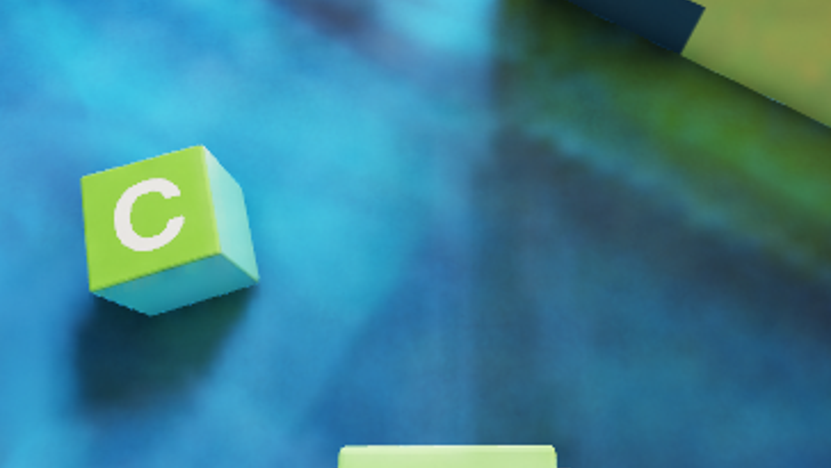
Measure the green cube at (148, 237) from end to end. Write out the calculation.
Actual size ~ 4.0 cm
Edge pixels: (87, 254), (246, 210)
Apparent size = sqrt((246 - 87)**2 + (254 - 210)**2) = 165 px
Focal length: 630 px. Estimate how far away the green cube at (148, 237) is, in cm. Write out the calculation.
Distance from the camera = focal length * actual size / apparent size = 630 * 4.0 / 165 = 15.3 cm
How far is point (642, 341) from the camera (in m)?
0.167
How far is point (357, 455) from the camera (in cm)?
8.6
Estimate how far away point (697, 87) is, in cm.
19.9
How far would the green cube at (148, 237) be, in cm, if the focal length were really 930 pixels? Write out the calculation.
Distance from the camera = focal length * actual size / apparent size = 930 * 4.0 / 165 = 22.5 cm
